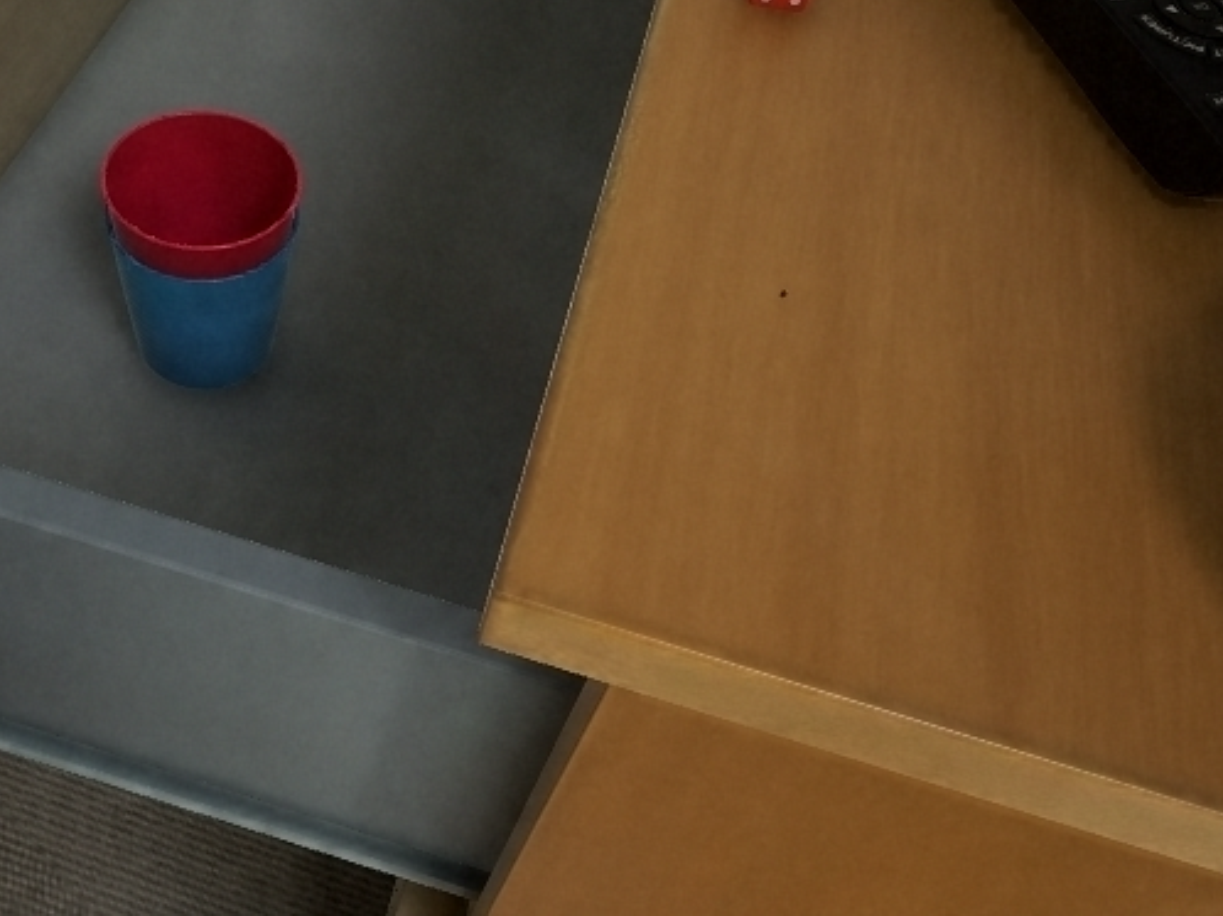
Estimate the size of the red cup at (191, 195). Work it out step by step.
True size ≈ 7.3 cm
Edges: (103, 195), (299, 195)
Size in pixels = 299 − 103 = 196 px
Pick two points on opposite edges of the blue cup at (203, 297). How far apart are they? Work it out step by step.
True size ≈ 6.0 cm
Edges: (125, 297), (281, 297)
Size in pixels = 281 − 125 = 156 px
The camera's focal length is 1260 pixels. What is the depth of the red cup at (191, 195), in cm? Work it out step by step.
Depth = focal length × true size ÷ size in pixels = 1260 × 7.3 ÷ 196 = 46.9 cm
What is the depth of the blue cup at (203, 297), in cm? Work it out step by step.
Depth = focal length × true size ÷ size in pixels = 1260 × 6.0 ÷ 156 = 48.5 cm
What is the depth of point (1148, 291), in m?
0.29
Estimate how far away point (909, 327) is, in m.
0.27
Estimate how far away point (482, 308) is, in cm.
57.4
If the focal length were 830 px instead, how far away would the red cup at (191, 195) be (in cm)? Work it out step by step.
Depth = focal length × true size ÷ size in pixels = 830 × 7.3 ÷ 196 = 30.9 cm
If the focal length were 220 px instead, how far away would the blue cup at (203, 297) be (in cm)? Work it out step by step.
Depth = focal length × true size ÷ size in pixels = 220 × 6.0 ÷ 156 = 8.5 cm
